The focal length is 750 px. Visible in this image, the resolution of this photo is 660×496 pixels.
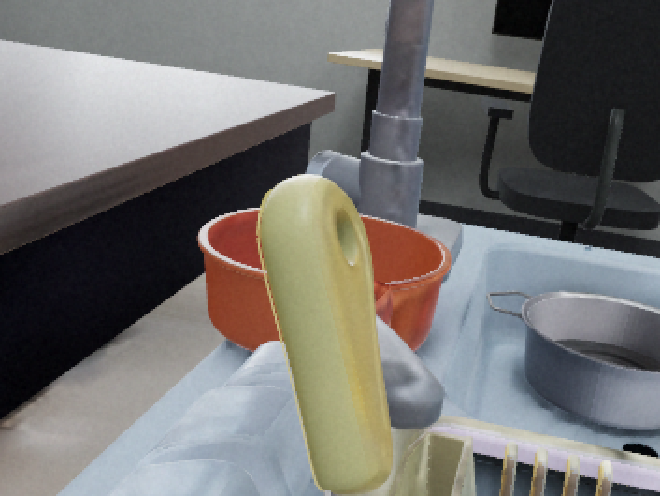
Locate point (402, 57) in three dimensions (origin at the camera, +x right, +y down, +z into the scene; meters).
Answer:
(0.032, -0.080, 0.325)

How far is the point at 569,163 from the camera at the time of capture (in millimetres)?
2019

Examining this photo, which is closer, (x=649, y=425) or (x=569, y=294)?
(x=649, y=425)

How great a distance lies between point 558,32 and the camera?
1.880 metres

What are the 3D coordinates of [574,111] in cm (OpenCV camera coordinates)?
(64.6, -36.1, 195.7)

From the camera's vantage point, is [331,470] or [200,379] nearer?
[331,470]

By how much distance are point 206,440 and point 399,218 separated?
0.196m

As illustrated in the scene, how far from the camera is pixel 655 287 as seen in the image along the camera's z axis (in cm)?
39.4

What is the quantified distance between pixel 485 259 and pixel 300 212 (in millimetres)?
267

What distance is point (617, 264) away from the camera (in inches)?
15.70

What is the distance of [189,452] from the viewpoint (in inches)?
6.26

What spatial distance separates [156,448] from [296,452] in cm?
3.7

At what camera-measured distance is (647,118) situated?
1939mm

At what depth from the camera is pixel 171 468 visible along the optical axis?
0.484 feet

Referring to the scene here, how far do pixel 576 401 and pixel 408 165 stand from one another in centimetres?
13.2

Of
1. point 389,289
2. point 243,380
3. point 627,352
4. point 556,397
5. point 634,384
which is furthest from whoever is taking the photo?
point 627,352

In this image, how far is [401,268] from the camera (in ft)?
0.988

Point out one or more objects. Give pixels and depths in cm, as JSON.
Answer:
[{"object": "knife", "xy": [326, 341], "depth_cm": 12.7}]
